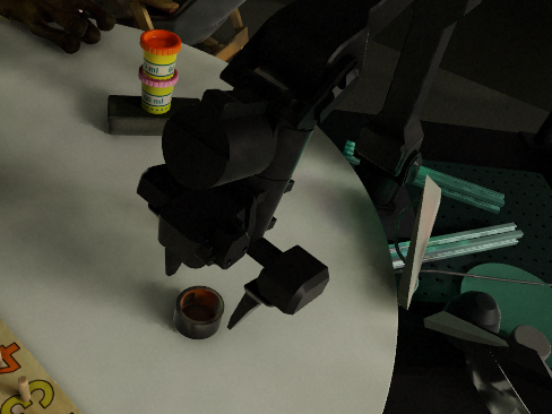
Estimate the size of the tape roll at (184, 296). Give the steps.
True size ≈ 5.0 cm
Edges: (198, 286), (198, 339)
Size in the image = 339 - 286 = 53 px
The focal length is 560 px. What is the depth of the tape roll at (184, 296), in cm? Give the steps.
Distance = focal length × true size / size in the image = 560 × 5.0 / 53 = 52.8 cm
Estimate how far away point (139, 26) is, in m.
2.270
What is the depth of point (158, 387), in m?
0.497
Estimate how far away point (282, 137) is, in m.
0.429
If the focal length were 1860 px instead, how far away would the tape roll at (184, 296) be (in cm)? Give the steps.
Distance = focal length × true size / size in the image = 1860 × 5.0 / 53 = 175.5 cm
